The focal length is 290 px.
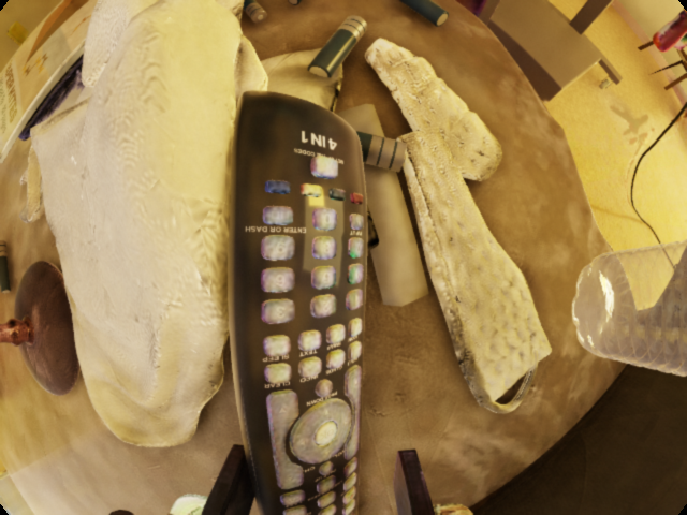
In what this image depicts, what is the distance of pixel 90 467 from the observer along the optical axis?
0.371 feet

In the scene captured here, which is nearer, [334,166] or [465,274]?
[334,166]

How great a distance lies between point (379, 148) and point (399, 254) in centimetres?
4.8

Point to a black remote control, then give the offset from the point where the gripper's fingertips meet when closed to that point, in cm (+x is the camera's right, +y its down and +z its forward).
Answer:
(313, 319), offset (-0.1, -6.1, -1.2)

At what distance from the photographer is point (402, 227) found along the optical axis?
0.13 metres

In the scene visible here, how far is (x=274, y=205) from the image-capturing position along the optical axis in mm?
73

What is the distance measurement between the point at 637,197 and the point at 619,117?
1.312 feet

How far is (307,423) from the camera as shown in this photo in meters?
0.08

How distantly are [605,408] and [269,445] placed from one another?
0.691 feet

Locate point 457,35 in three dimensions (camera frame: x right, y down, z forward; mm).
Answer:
(77, -149, 146)

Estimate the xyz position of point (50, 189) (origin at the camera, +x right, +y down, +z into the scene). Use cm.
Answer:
(-13.7, -3.2, 8.4)

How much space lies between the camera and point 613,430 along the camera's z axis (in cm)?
10.0

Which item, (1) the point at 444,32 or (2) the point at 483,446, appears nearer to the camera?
(2) the point at 483,446

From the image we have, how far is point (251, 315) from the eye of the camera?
0.07m

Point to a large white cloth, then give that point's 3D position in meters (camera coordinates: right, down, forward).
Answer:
(137, 163), at (-0.050, -0.023, 0.056)

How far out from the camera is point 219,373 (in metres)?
0.10

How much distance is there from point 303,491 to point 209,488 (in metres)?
0.09

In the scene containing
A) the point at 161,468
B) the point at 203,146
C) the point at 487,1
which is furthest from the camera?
the point at 487,1

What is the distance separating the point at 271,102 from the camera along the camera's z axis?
75 mm
